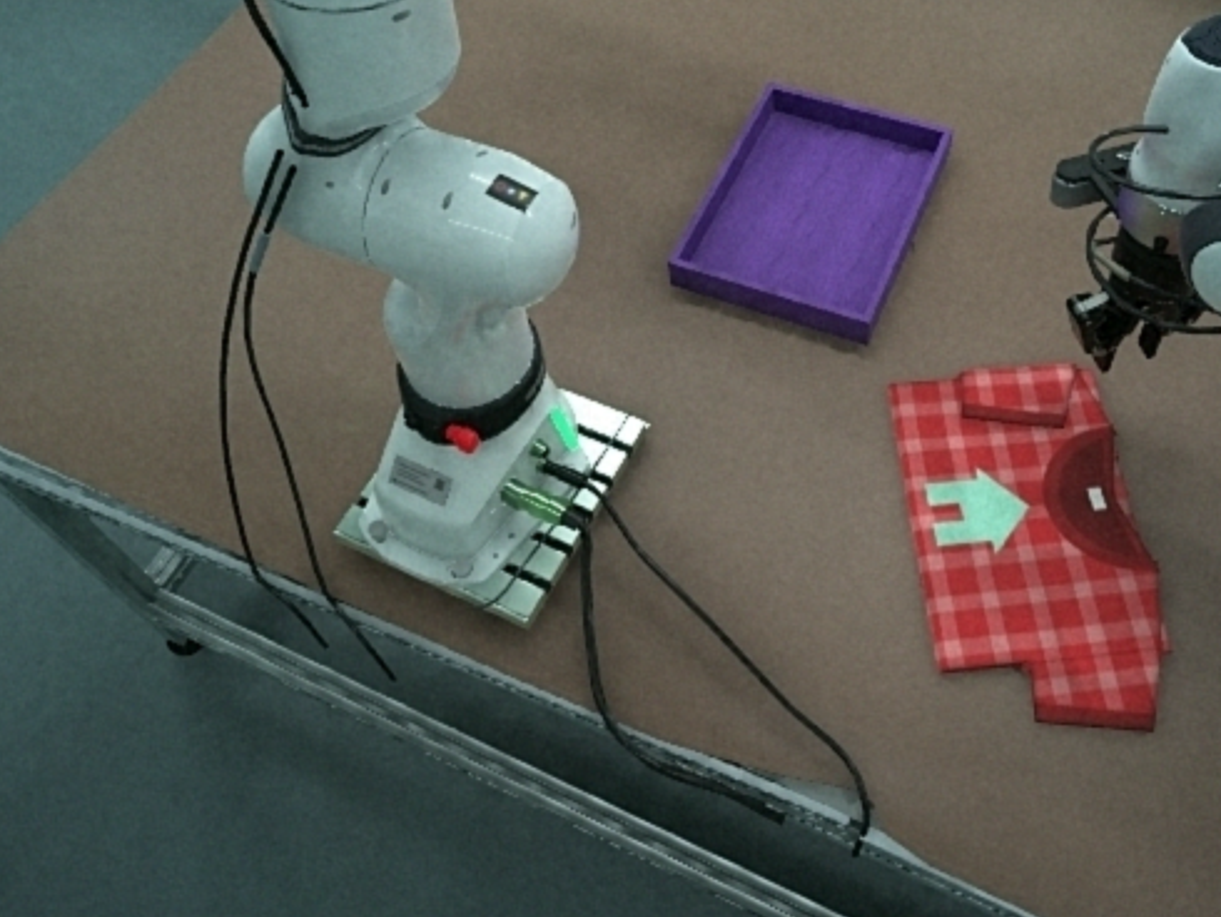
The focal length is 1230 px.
Edge to edge, how wide is the box near column 796, row 225 (meters)? Leave out the unit.

0.22

